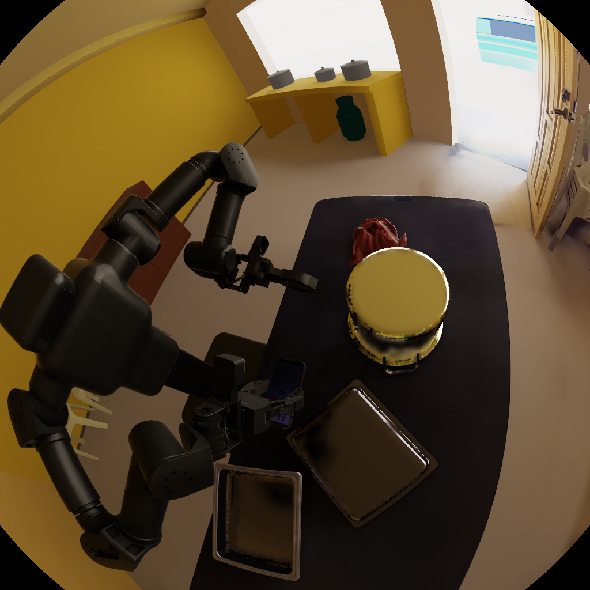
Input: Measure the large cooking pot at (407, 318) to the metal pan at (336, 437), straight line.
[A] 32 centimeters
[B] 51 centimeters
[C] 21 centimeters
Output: A
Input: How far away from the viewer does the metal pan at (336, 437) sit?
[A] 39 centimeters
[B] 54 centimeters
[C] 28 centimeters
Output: B
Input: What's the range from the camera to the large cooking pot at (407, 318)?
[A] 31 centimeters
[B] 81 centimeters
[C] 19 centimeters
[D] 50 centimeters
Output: D
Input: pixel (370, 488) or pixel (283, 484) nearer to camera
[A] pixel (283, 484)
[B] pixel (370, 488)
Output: B
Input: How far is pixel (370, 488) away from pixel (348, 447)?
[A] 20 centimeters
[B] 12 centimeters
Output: B
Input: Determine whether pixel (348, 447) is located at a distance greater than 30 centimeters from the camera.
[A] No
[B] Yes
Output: B
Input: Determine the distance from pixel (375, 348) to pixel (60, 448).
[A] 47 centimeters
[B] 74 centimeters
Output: B
